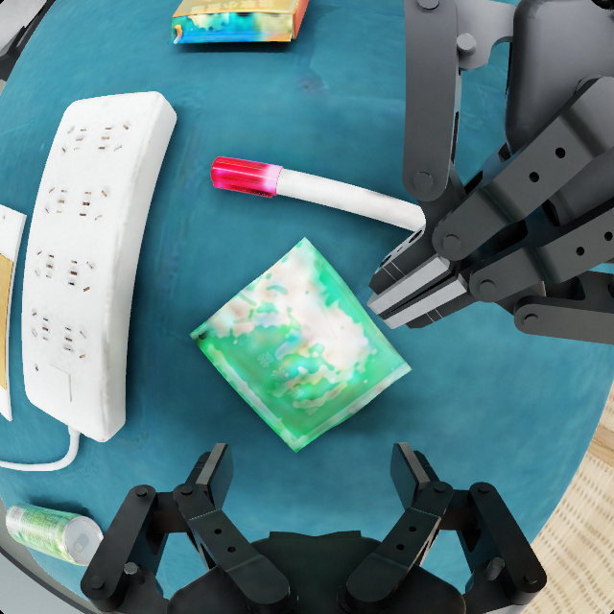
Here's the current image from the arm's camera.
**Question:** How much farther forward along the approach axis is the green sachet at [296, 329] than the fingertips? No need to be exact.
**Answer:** 2 centimeters.

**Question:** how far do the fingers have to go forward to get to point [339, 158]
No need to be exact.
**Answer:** 3 centimeters.

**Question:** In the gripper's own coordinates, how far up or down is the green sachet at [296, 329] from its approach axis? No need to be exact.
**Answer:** 7 centimeters up.

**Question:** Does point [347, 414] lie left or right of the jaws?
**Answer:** Right.

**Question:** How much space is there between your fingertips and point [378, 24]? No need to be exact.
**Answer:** 29 centimeters.

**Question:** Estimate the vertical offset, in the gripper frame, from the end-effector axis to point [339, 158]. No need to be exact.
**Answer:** 16 centimeters up.

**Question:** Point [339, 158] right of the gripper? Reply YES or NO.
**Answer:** YES.

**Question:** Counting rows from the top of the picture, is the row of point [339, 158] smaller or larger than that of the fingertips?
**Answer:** Smaller.

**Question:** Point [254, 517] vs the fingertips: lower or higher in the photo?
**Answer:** Lower.

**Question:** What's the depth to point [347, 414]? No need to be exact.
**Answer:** 17 centimeters.

